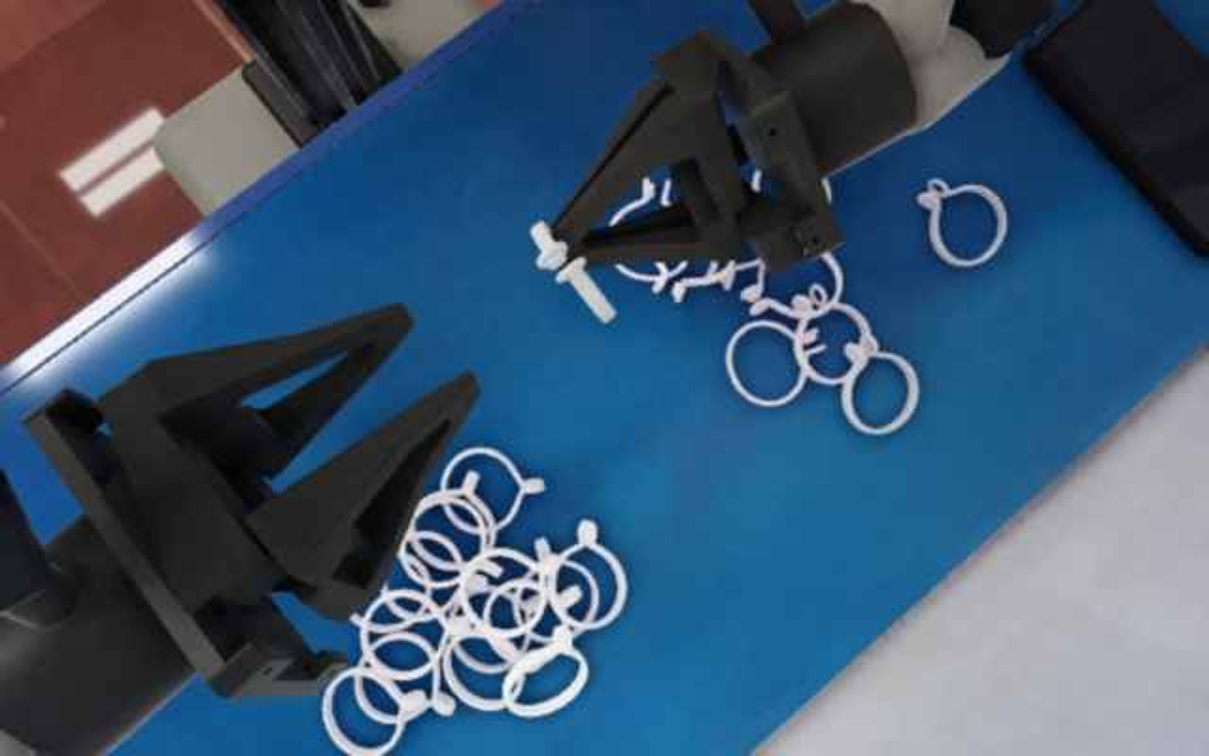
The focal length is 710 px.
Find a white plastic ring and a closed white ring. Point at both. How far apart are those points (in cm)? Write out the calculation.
White plastic ring: pixel (599, 309), depth ≈ 27.1 cm
Closed white ring: pixel (546, 569), depth ≈ 34.9 cm
Gap across the image ≈ 12.3 cm
Depth gap = 34.9 - 27.1 = 7.8 cm
Total distance = √(gap across the image² + depth gap²) = √(12.3² + 7.8²) = 14.6 cm
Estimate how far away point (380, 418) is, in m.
0.379
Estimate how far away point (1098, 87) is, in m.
0.414
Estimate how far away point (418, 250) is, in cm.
38.6
